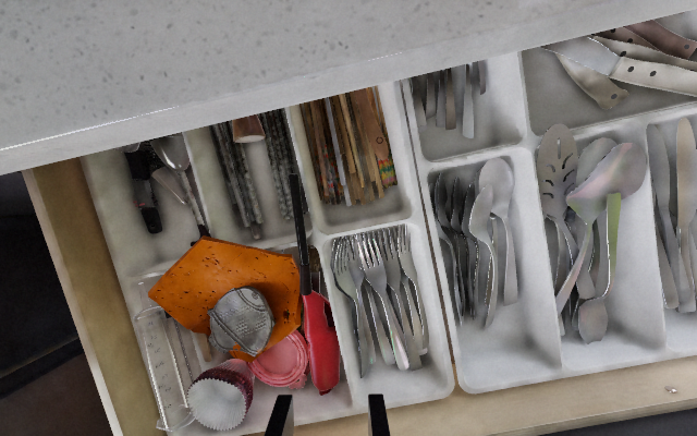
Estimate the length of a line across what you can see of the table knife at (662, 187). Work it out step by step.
True size ≈ 22.9 cm
Endpoints: (652, 124), (682, 301)
Size in pixels = √((682 - 652)² + (301 - 124)²) = 180 px
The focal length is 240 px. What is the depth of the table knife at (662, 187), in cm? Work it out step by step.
Depth = focal length × true size / size in pixels = 240 × 22.9 / 180 = 30.5 cm
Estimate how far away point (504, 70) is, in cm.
26.7
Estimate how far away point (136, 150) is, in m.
0.300
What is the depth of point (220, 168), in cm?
30.8
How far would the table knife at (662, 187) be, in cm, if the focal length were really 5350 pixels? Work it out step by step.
Depth = focal length × true size / size in pixels = 5350 × 22.9 / 180 = 680.6 cm
